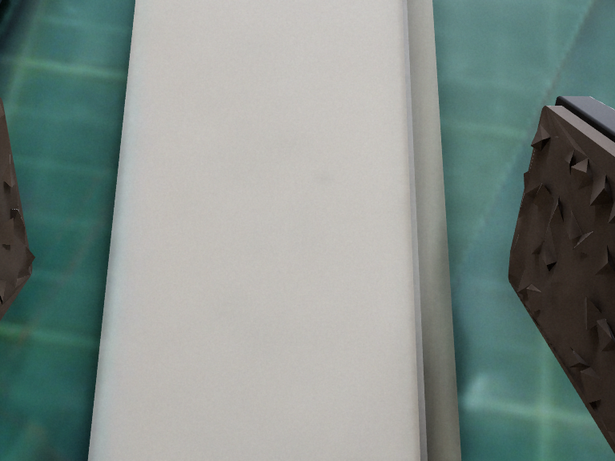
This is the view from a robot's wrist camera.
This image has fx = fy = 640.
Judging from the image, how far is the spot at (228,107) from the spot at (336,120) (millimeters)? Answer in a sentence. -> The spot at (228,107) and the spot at (336,120) sit about 16mm from each other.
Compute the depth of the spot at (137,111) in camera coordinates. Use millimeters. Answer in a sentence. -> The range from the camera to the spot at (137,111) is 94mm.
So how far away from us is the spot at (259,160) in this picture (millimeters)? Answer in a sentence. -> The spot at (259,160) lies at roughly 92mm from the camera.
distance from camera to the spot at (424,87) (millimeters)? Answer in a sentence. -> The distance between the lens and the spot at (424,87) is 106mm.
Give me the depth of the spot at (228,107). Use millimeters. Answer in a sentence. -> The spot at (228,107) lies at roughly 94mm from the camera.
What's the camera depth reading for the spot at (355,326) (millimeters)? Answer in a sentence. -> The scene depth at the spot at (355,326) is 85mm.
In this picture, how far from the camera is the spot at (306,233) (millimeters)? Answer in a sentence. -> Relative to the camera, the spot at (306,233) sits at a depth of 88mm.
